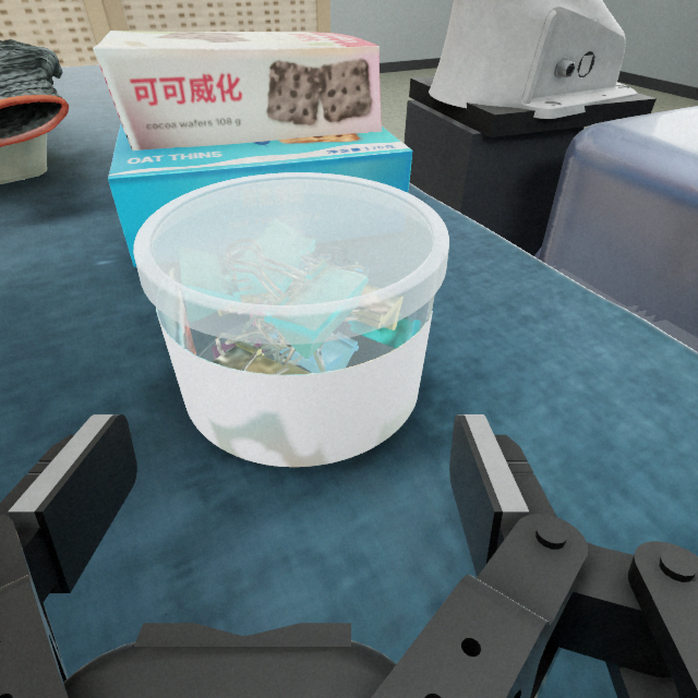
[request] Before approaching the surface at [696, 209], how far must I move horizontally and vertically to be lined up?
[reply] Right 10.2in / up 0.8in
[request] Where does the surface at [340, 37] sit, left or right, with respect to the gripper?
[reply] Right
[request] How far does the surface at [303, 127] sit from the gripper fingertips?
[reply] 8.5in
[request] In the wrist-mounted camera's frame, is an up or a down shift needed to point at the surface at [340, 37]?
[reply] Up
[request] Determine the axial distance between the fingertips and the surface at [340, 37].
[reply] 9.5in
